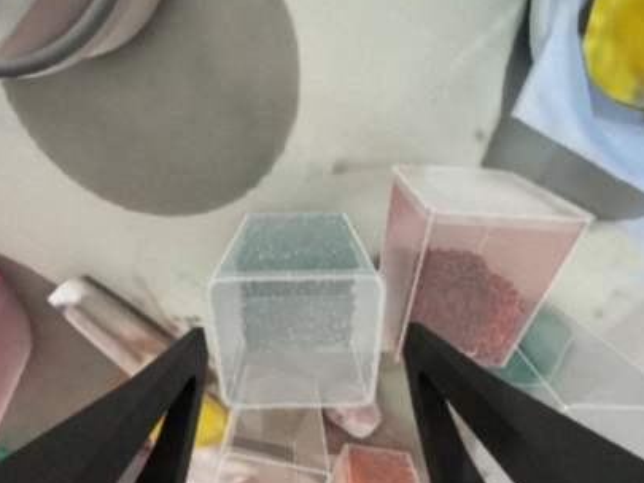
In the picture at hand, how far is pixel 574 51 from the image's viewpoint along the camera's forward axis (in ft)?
0.334

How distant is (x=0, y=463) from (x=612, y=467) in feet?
0.302

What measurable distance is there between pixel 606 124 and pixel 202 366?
0.166 metres

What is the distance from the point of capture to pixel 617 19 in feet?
0.391

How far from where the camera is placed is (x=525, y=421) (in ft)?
0.207

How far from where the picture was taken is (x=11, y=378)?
5.99 inches

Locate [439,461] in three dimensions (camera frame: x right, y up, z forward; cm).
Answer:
(2.9, -5.7, 9.0)

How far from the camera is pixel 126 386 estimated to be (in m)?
0.073

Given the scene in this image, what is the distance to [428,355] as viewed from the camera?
0.096m

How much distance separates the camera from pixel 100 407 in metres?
0.065

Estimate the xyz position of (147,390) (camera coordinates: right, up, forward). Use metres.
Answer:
(-0.038, -0.032, 0.072)

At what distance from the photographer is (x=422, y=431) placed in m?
0.100

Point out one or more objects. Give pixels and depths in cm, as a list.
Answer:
- clear box (261,456): 14.3 cm
- teal bead container (283,248): 12.0 cm

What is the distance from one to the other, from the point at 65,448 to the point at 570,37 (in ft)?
0.466
